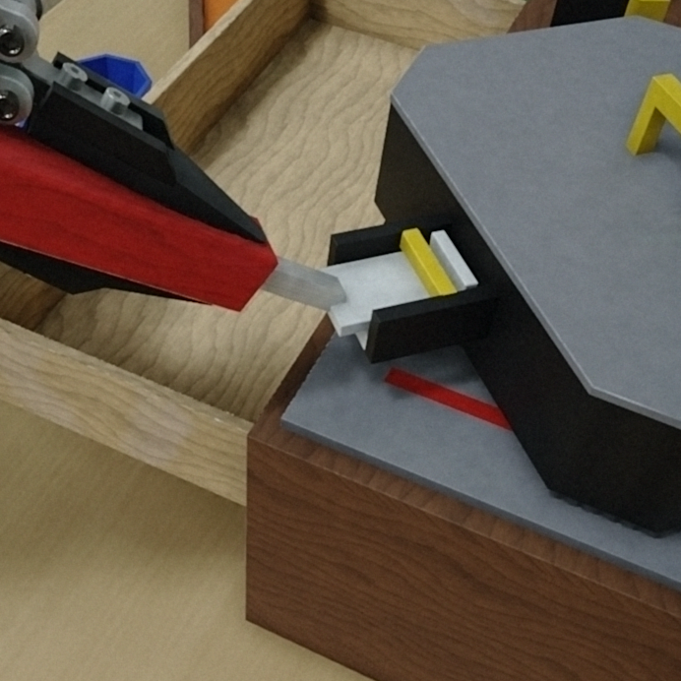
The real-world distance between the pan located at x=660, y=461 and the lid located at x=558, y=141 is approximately 10 cm.
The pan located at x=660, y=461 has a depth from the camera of 24 cm.
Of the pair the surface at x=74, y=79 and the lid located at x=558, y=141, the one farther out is the lid located at x=558, y=141.
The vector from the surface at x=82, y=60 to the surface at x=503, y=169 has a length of 33 cm.
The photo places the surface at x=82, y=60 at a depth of 53 cm.
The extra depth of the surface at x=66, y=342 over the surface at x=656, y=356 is 12 cm.
